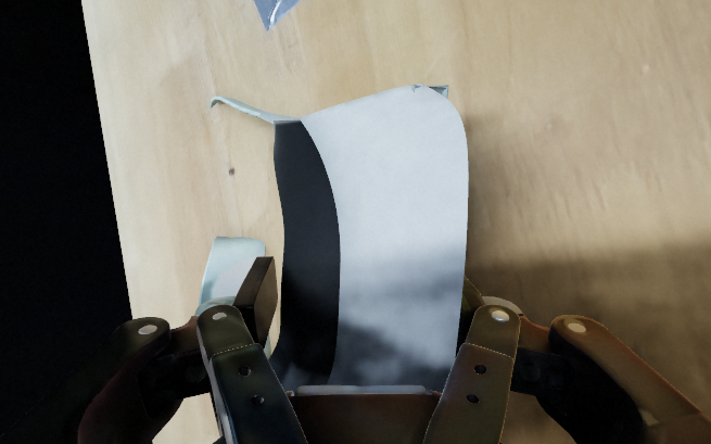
the point at (551, 21) camera depth: 6.0 inches
sensor-to-point at (296, 421) distance: 2.7 inches
depth at the point at (306, 242): 5.5 inches
the point at (115, 184) depth value: 12.7 inches
